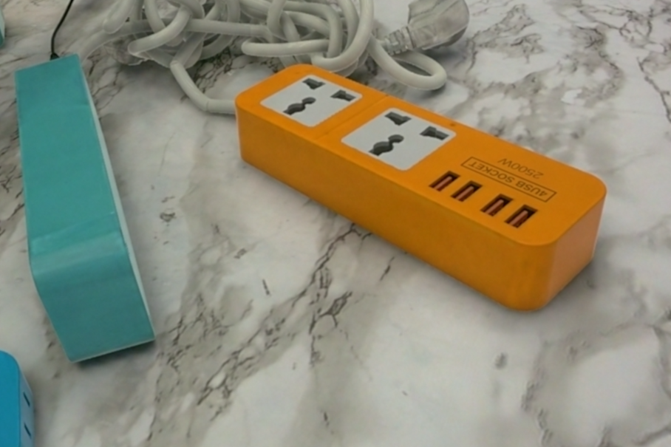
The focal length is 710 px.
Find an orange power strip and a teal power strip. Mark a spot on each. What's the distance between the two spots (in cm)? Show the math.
Orange power strip: pixel (512, 224), depth ~ 24.3 cm
Teal power strip: pixel (94, 263), depth ~ 22.7 cm
Offset in the image plane ~ 14.0 cm
Depth offset = 24.3 - 22.7 = 1.6 cm
Total distance = sqrt(offset in the image plane**2 + depth offset**2) = sqrt(14.0**2 + 1.6**2) = 14.1 cm
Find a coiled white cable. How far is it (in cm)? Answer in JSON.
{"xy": [440, 13], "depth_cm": 37.9}
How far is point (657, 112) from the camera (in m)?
0.336
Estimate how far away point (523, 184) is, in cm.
25.7
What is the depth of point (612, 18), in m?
0.414
